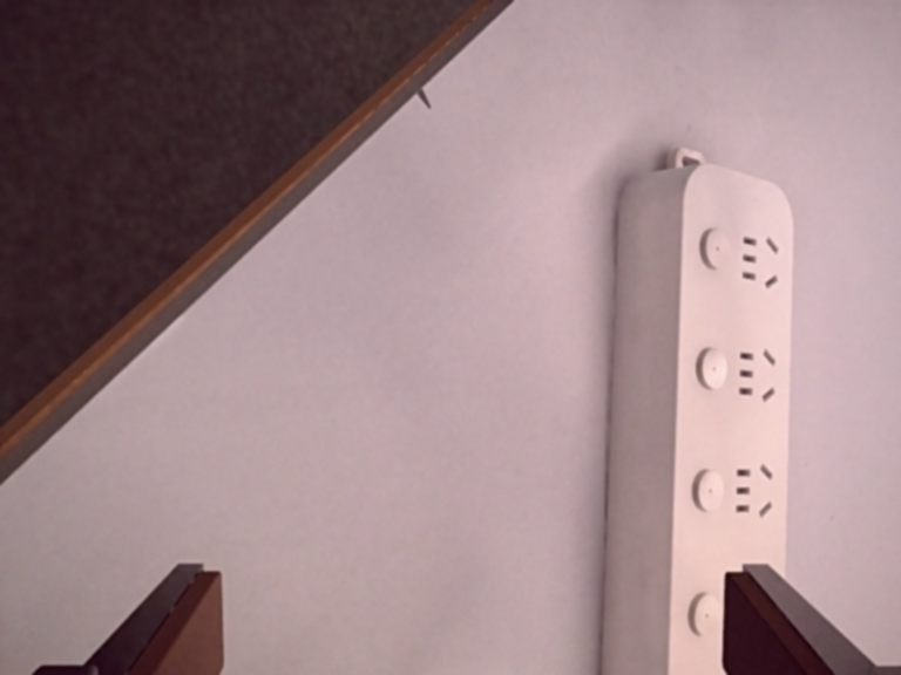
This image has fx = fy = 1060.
Query: From the wrist cam's point of view, where is the white power strip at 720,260 relative to the gripper's aim, horizontally and vertically? Answer in a sentence.
Result: To aim the arm at the white power strip, jog it 9.1 cm right and 4.4 cm up.
Query: distance from camera to the surface at 727,183? Answer in a sentence.
Result: The estimated depth of the surface at 727,183 from the camera is 37.9 cm.
Query: How much lateral travel brings the tool tip in line with the surface at 886,72? Answer in a sentence.
Result: The off-center distance of the surface at 886,72 from the gripper centerline is 20.9 cm right.
Query: What two moves in the plane perpendicular to the gripper's axis would put the TCP in line with the surface at 727,183? Answer in a sentence.
Result: To center the surface at 727,183 on the tool axis, the gripper moves 9.6 cm right and 7.1 cm up.
Query: What's the camera depth reading for the white power strip? Answer in a sentence.
Result: The camera sees the white power strip at a depth of 37.1 cm.
